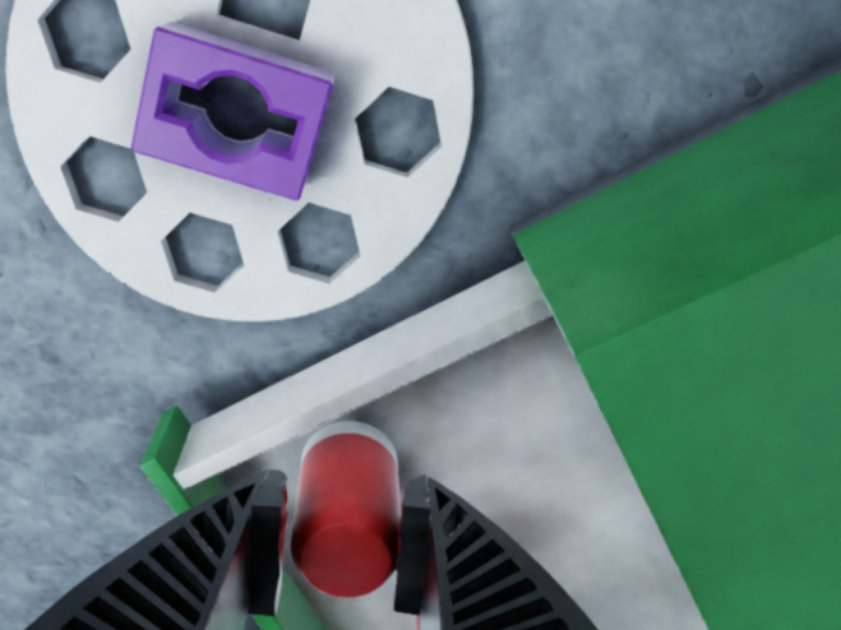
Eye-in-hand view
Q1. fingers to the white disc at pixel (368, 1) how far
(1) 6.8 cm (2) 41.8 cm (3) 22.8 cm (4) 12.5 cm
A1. 1

